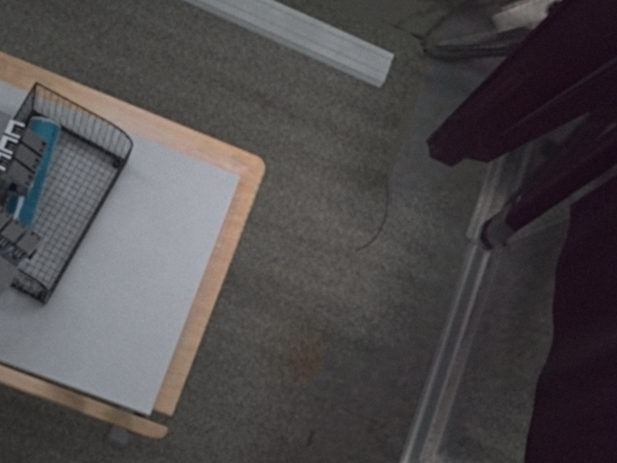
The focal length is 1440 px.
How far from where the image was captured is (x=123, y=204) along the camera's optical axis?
2757 millimetres

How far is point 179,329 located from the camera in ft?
8.93

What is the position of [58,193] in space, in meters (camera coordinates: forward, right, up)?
(2.735, -0.472, 0.072)

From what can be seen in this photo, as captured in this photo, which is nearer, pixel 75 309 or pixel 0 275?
pixel 0 275

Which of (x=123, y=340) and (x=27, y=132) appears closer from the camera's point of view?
(x=27, y=132)

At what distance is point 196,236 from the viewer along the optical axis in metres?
2.77

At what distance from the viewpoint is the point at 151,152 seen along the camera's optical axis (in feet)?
9.17

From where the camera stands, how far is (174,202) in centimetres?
278.0

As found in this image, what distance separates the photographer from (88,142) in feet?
9.09

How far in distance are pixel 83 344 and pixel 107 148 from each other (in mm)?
383

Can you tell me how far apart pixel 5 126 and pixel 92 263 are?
353 millimetres

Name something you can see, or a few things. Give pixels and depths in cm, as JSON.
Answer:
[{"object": "black wire basket", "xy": [44, 294], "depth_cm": 267.5}]

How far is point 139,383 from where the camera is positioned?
2681mm

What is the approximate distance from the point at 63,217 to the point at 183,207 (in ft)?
0.75

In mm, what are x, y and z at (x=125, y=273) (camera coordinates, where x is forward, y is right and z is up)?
(2725, -345, -80)

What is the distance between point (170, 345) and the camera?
8.896 ft

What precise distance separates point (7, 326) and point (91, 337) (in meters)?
0.15
